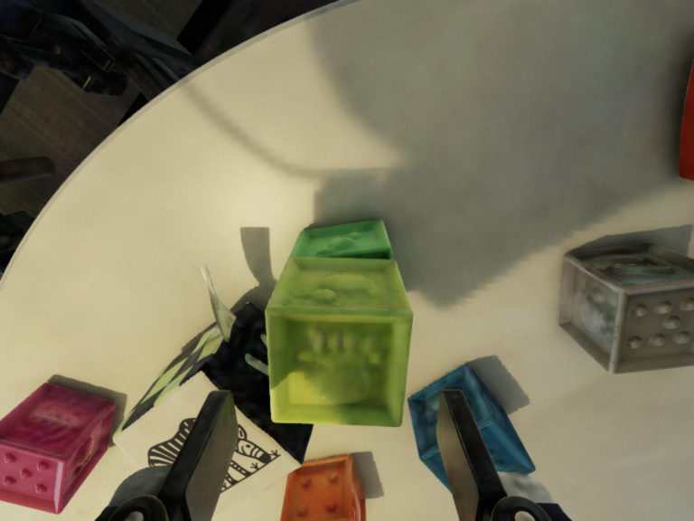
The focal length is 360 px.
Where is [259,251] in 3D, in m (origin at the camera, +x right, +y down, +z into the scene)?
(-0.058, -0.006, 0.238)

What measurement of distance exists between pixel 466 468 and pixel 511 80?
7.75 inches

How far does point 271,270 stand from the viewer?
0.798 feet

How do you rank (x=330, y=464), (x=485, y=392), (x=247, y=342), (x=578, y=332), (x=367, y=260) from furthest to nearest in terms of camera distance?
(x=330, y=464)
(x=485, y=392)
(x=578, y=332)
(x=247, y=342)
(x=367, y=260)

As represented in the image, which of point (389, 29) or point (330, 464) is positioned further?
point (330, 464)

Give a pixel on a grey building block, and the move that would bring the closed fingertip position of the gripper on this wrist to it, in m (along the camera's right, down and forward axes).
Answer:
(621,316), offset (0.148, -0.020, 0.061)

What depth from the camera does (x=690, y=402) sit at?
0.279 m

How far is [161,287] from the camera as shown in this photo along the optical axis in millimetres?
248

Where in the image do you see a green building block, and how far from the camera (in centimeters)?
(353, 234), 21.4 centimeters

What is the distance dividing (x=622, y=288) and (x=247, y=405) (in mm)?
202

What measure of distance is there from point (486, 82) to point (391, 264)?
11.9 centimetres

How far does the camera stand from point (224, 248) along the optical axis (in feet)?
0.780

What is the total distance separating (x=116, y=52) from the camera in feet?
0.899

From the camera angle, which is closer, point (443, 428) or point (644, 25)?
point (443, 428)

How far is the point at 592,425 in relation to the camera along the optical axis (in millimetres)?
288

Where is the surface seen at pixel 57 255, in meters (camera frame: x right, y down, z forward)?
(-0.193, -0.003, 0.241)

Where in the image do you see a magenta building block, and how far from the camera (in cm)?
(47,453), 23.3 cm

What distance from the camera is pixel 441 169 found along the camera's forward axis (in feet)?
0.717

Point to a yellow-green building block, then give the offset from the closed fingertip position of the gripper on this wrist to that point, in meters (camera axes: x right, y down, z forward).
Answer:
[344, 345], offset (0.003, -0.016, 0.009)

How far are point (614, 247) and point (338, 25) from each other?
0.215m

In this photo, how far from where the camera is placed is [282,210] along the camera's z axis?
228 mm
